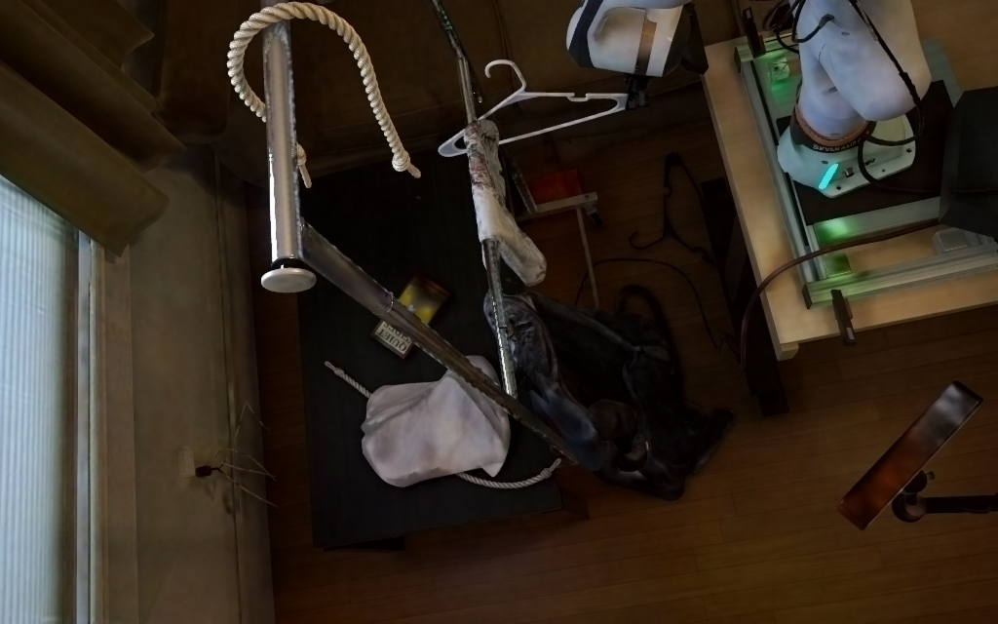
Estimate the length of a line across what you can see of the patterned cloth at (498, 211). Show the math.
True size ≈ 35.2 cm
Edge pixels: (466, 124), (525, 284)
Apparent size = √((525 - 466)² + (284 - 124)²) = 171 px
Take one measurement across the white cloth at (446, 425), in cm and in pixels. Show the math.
True size ≈ 32.3 cm
Edge pixels: (364, 435), (508, 418)
Apparent size = √((508 - 364)² + (435 - 418)²) = 145 px
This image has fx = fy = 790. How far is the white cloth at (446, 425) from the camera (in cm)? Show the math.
Distance from the camera = focal length × true size / apparent size = 790 × 32.3 / 145 = 176.0 cm
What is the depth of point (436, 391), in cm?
171.0
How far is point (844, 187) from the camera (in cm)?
137.4
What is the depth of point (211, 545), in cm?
201.5
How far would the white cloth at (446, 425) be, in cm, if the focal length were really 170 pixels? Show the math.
Distance from the camera = focal length × true size / apparent size = 170 × 32.3 / 145 = 37.9 cm
